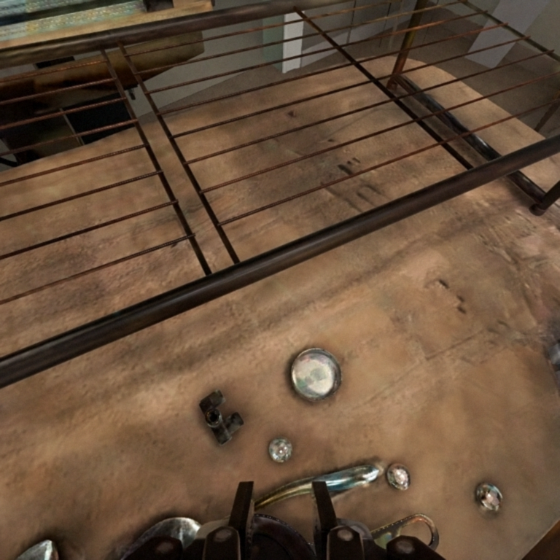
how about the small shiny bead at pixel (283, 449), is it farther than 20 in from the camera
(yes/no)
no
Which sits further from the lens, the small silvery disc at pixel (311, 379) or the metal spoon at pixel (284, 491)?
the small silvery disc
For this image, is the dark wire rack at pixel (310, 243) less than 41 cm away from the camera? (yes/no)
yes
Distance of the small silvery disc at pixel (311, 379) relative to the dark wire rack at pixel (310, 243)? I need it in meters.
0.149 m
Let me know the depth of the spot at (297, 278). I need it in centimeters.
35.5 cm
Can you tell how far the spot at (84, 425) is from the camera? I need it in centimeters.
27.8 cm
